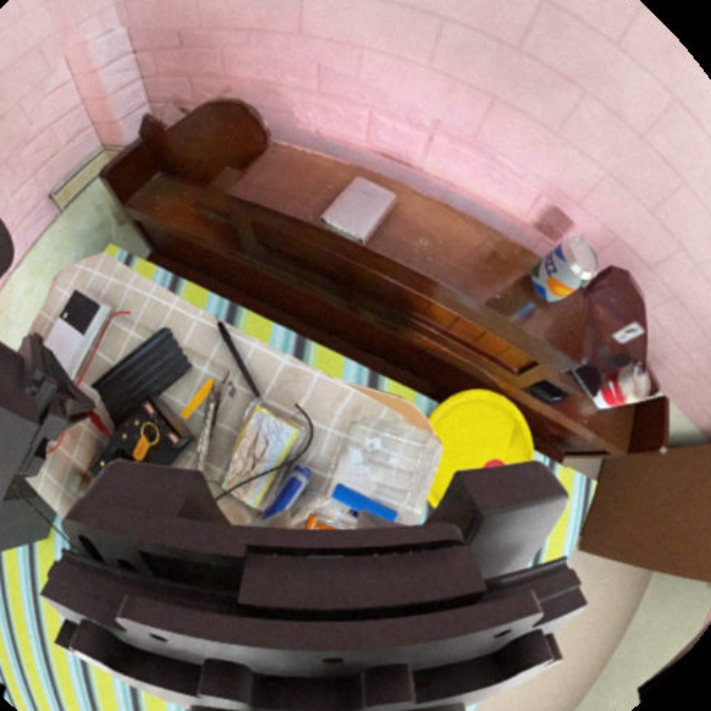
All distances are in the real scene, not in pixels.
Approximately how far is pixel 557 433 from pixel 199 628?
891 mm

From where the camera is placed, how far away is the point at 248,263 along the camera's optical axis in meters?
0.579

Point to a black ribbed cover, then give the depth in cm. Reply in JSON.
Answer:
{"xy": [129, 384], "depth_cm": 31.4}

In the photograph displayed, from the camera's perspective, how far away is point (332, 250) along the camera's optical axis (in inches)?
17.09

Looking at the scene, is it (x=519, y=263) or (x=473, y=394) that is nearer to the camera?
(x=519, y=263)

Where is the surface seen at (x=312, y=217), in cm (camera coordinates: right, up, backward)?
(-5.4, 18.2, -39.8)

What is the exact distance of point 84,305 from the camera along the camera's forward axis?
30.3 cm

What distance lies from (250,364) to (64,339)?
252mm

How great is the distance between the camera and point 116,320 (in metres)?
0.332

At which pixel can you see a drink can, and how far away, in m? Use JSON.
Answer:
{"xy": [574, 271], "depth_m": 0.335}

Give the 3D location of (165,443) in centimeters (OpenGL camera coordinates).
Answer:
(-19.8, -9.4, -29.2)

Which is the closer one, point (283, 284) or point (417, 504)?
point (417, 504)

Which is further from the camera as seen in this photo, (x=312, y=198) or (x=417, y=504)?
(x=312, y=198)

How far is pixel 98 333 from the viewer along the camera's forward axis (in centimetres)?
32.4

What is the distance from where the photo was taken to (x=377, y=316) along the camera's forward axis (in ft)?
1.846

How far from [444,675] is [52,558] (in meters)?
0.841

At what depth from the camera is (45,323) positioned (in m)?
0.311

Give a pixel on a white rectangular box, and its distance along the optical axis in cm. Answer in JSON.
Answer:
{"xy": [82, 312], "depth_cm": 30.0}

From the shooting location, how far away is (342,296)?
554 mm

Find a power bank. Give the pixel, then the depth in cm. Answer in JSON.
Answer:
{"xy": [355, 204], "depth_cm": 38.9}

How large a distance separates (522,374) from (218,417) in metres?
0.474
